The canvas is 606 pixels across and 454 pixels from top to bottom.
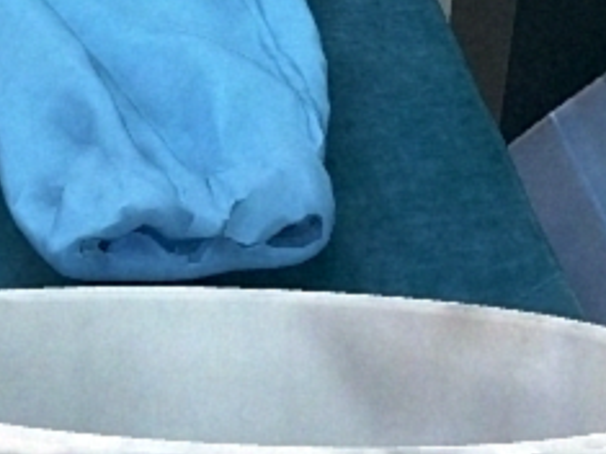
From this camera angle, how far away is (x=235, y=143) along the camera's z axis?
56.2cm

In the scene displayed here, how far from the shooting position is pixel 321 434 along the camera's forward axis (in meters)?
0.168

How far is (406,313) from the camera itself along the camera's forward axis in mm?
166

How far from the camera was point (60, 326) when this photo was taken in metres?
0.164

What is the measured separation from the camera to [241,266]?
554 millimetres

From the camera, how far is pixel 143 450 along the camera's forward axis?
99 millimetres

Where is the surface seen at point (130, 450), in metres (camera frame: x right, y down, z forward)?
(-0.010, 0.013, 0.099)

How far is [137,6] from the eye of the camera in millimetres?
638

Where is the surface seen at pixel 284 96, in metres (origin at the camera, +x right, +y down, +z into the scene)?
(-0.006, -0.043, 0.579)

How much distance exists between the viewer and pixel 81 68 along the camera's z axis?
21.73 inches

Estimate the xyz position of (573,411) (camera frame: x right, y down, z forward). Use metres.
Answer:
(0.024, 0.016, 0.152)

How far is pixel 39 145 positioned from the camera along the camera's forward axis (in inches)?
21.68
